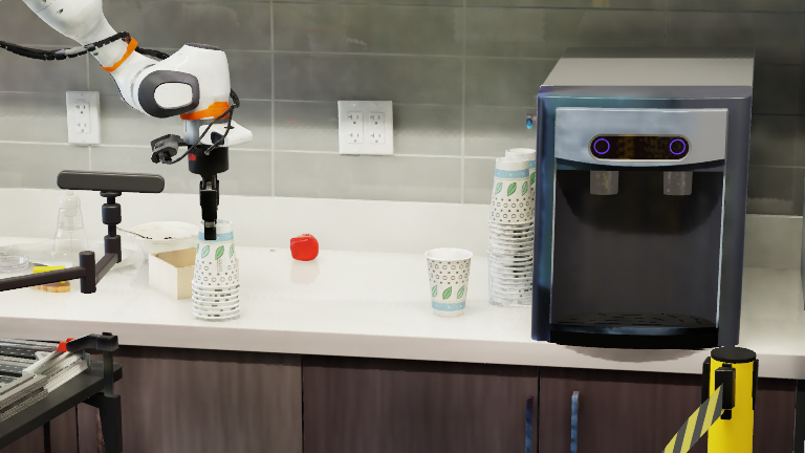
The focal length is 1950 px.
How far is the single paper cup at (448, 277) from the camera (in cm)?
378.7
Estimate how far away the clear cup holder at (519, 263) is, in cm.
379.0
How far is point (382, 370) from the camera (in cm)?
351.5
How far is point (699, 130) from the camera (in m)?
3.290
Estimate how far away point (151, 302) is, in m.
3.694
